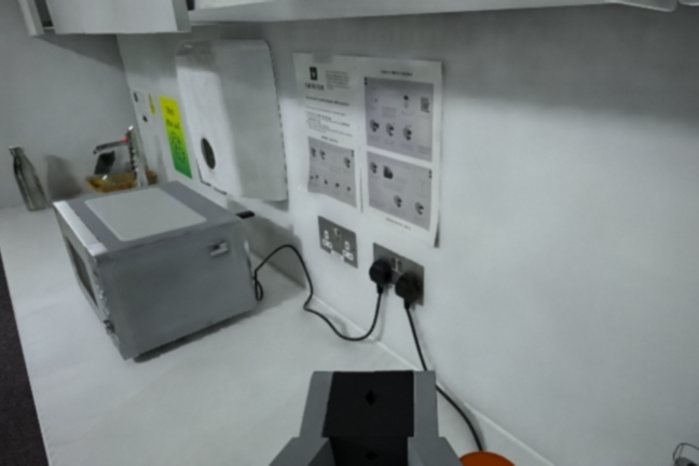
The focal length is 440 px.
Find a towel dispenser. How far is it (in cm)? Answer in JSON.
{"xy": [250, 111], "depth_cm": 98.6}
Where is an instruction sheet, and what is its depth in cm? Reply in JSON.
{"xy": [393, 152], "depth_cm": 77.6}
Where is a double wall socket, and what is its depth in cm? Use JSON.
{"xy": [336, 234], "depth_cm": 99.5}
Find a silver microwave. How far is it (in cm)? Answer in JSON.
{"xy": [173, 242], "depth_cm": 90.6}
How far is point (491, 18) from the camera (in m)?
0.566
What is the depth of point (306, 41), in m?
0.873
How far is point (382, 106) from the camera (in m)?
0.763
